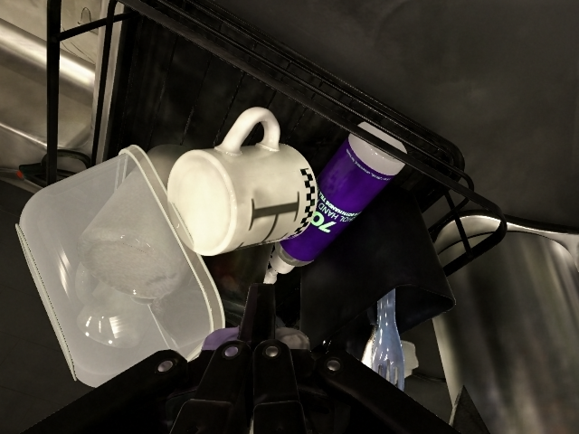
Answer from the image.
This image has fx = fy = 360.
To grasp the white mug near <225, 184>, the gripper must open about 4.1 inches.
Of the utensils and the white mug near <225, 184>, the one with the larger depth is the utensils.
In the real scene, the utensils near <387, 328> and the black dish rack near <447, 181> are separated by 5.6 inches, point to point.
